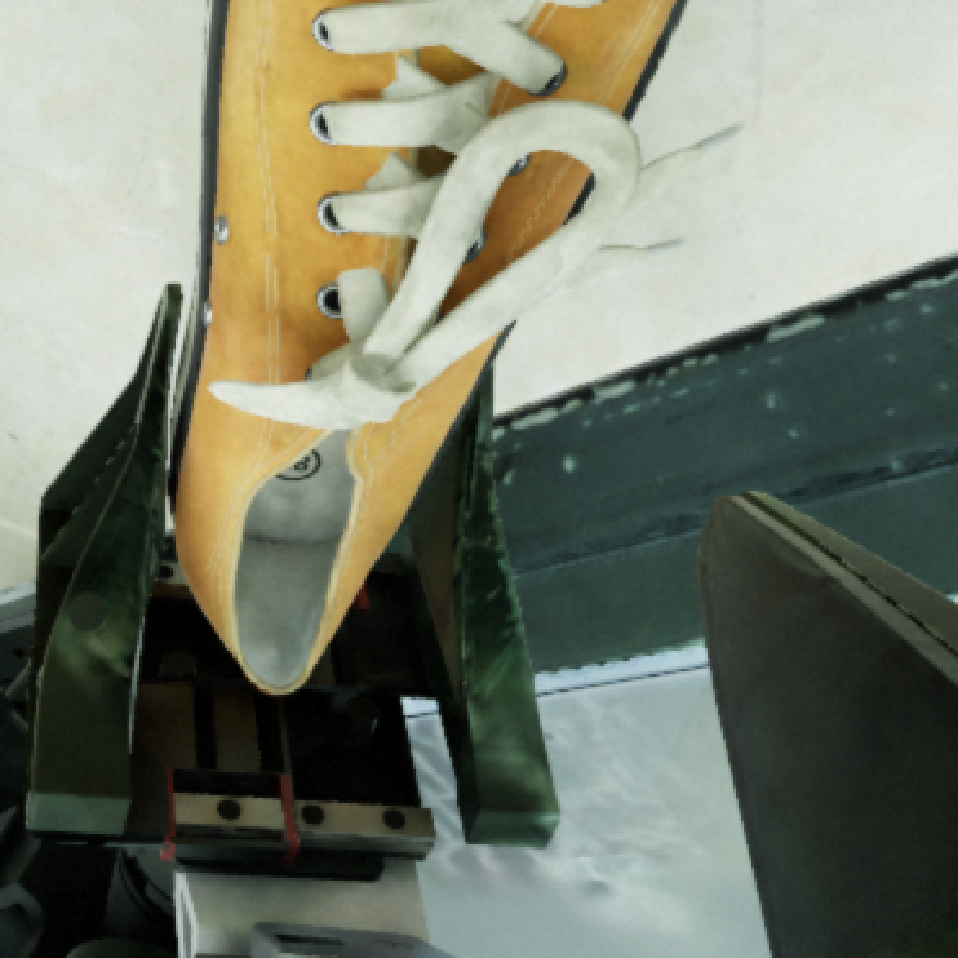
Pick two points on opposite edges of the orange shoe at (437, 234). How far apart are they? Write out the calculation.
Actual span: about 9.3 cm
Edges: (199, 214), (660, 254)
Span in pixels = sqrt((660 - 199)^2 + (254 - 214)^2) = 463 px
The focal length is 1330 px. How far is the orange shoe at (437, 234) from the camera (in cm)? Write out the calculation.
Depth = focal length * actual span / span in pixels = 1330 * 9.3 / 463 = 26.7 cm
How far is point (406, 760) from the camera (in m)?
0.34
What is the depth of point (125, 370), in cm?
55.3
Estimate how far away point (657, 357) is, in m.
0.45
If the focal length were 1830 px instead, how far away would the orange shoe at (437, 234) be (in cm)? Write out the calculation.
Depth = focal length * actual span / span in pixels = 1830 * 9.3 / 463 = 36.8 cm
